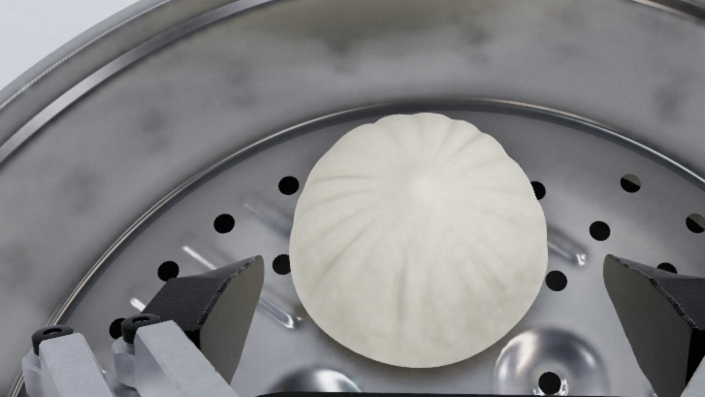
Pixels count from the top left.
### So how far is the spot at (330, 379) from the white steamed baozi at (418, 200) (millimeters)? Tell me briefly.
approx 70 millimetres

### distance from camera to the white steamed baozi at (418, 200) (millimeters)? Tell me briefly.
Maybe 190 millimetres.

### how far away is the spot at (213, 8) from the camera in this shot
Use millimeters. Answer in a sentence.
It's roughly 200 millimetres from the lens.

